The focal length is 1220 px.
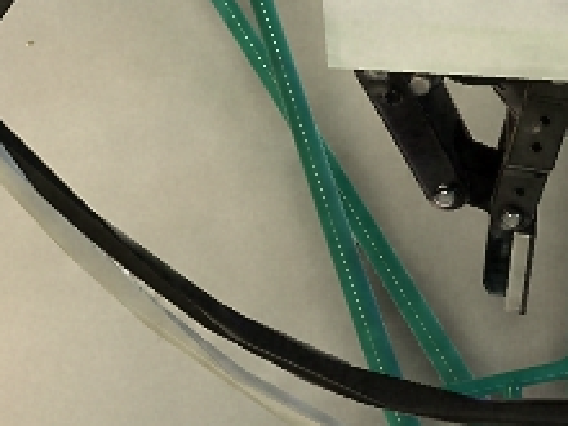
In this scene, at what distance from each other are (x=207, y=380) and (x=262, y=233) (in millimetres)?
65

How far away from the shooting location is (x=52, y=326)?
16.84 inches

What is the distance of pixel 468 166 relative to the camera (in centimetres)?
34.3

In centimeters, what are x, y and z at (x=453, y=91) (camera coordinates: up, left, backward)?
(4.7, -6.5, -47.7)

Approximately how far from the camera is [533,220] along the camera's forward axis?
0.35m

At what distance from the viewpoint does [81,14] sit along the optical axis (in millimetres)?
552

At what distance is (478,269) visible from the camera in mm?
415

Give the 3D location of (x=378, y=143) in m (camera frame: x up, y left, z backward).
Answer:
(0.026, -0.036, -0.464)

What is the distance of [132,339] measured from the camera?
418 millimetres

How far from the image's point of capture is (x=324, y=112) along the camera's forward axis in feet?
1.58

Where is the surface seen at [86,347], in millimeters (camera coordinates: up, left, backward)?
(-47, 69, -419)

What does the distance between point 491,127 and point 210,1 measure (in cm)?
15.1

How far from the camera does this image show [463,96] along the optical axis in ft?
1.55

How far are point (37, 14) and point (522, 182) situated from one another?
0.30 metres

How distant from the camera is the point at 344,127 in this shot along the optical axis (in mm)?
473
